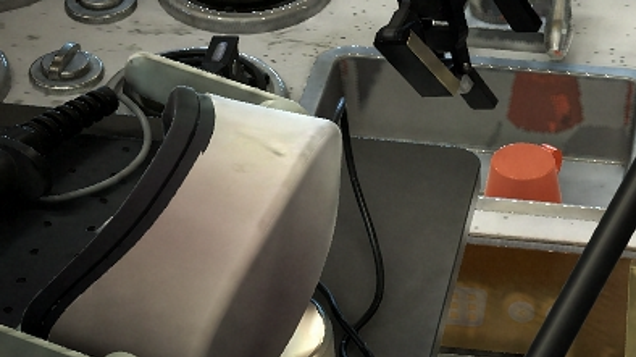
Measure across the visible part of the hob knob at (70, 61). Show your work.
True span ≈ 3.5 cm
Opposite edges: (45, 76), (85, 53)
Span in pixels = sqrt((85 - 45)^2 + (76 - 53)^2) = 46 px
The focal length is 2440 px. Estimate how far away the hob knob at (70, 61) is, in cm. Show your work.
Depth = focal length * true span / span in pixels = 2440 * 3.5 / 46 = 185.7 cm
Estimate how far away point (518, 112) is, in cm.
177.9
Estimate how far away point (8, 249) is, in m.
1.333
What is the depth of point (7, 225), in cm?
134.9
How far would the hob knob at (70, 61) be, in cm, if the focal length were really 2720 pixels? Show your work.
Depth = focal length * true span / span in pixels = 2720 * 3.5 / 46 = 207.0 cm
